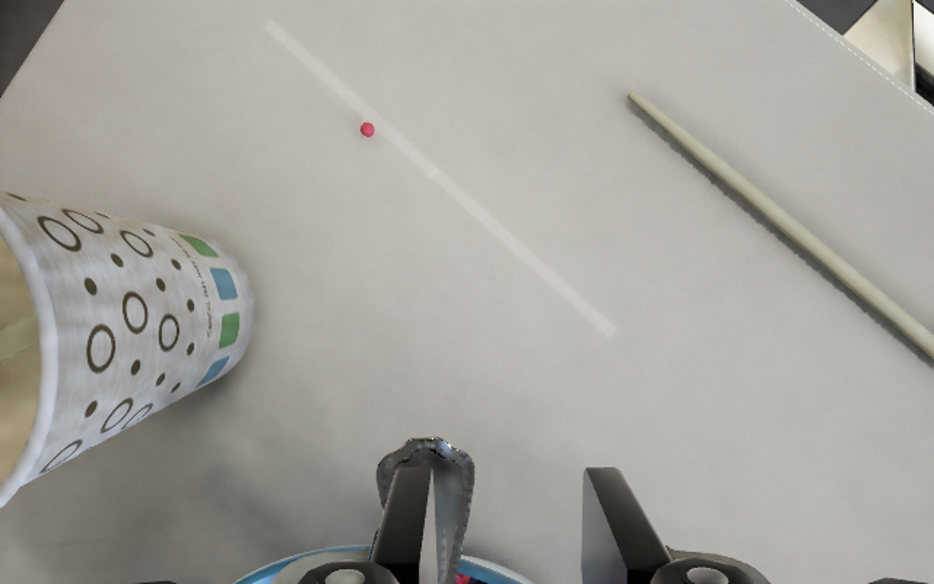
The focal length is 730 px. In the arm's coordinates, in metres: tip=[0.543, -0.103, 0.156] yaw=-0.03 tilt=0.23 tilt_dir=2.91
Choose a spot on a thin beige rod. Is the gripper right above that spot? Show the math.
Thin beige rod: at (804, 235)
Going straight down, the gripper lands at: (569, 393)
Error right in the image ≈ 0.070 m
Error up in the image ≈ 0.052 m
Image right, in the arm's axes = (cos(yaw), sin(yaw)) = (cos(-0.03), sin(-0.03)) = (1.000, -0.030)
Image up, in the arm's axes = (-sin(yaw), cos(yaw)) = (0.030, 1.000)
Move = error right × image right + error up × image up = 0.070 × (1.000, -0.030) + 0.052 × (0.030, 1.000) = (0.072, 0.050) m
Target = tip + move = (0.543, -0.103) + (0.072, 0.050) = (0.615, -0.053) m
Distance to move = √(0.072² + 0.050²) = 0.088 m
Lined up (within 0.02 m)? 0.088 ≥ 0.02, so no
